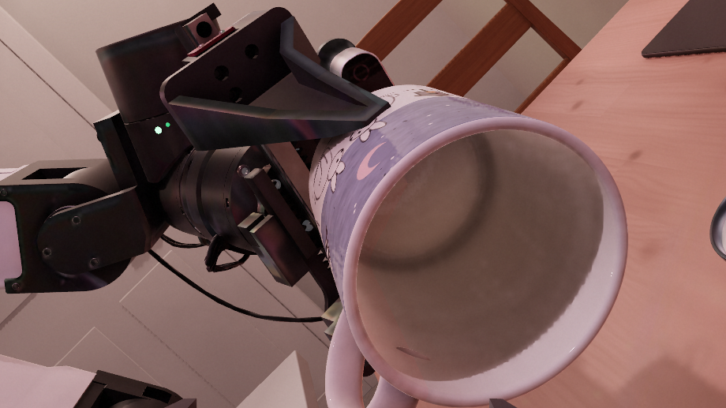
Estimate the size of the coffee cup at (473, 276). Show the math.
Physical span ≈ 8.5 cm
Opposite edges: (459, 96), (484, 406)
Span in the image = √((484 − 459)² + (406 − 96)²) = 311 px
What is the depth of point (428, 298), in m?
0.242
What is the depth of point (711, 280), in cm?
38.5
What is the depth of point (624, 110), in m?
0.636
